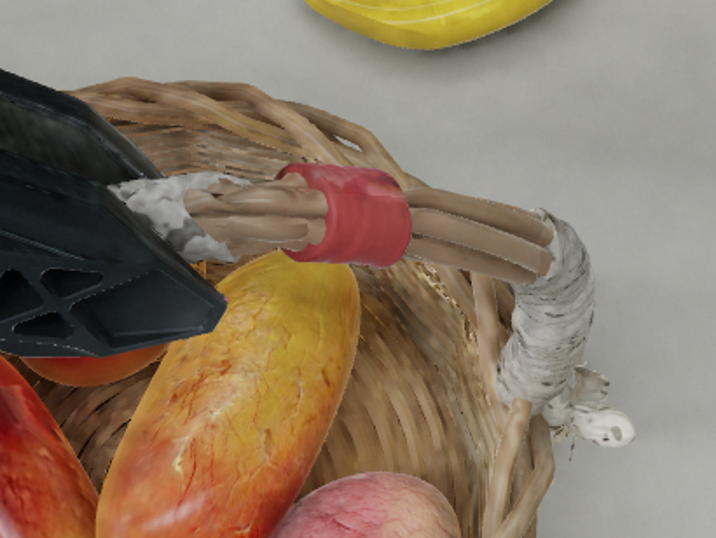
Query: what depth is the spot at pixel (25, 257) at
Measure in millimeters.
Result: about 214 mm
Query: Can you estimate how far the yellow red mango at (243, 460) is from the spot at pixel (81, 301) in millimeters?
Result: about 196 mm
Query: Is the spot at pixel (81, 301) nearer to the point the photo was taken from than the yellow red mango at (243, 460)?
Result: yes
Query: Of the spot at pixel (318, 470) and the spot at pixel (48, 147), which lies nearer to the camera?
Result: the spot at pixel (48, 147)
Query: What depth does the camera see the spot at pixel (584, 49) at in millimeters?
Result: about 570 mm
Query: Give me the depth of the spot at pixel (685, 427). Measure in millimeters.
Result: about 528 mm
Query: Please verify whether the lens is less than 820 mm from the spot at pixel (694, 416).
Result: yes
